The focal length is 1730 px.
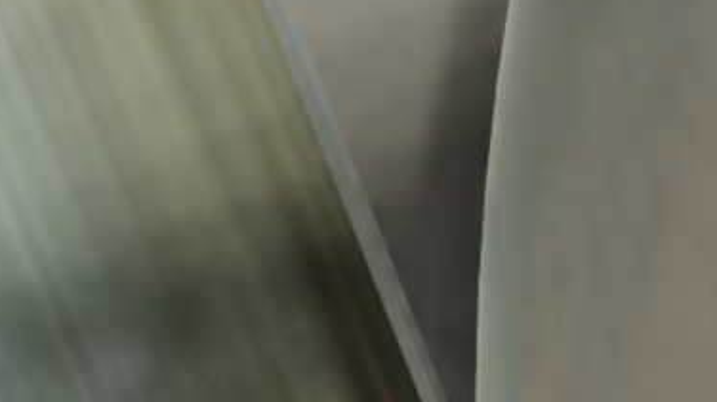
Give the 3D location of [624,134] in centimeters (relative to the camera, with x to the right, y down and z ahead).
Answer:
(1.7, -0.4, 11.2)

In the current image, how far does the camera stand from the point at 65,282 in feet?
0.590

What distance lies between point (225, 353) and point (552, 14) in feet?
0.244

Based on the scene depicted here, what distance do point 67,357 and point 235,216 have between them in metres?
0.023

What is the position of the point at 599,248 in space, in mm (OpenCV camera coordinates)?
(16, 3, 114)

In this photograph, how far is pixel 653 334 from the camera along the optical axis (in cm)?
10.9

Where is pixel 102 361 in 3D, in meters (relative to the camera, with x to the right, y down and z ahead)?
(-0.027, 0.017, 0.182)

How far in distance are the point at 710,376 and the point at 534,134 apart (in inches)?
1.00

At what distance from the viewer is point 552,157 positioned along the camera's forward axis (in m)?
0.121

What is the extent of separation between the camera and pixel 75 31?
0.178 meters

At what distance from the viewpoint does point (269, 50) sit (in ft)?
0.602

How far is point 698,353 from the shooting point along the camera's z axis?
10.6 cm

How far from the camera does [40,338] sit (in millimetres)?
180

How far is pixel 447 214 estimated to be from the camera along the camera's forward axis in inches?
7.10

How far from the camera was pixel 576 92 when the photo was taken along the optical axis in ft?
0.387
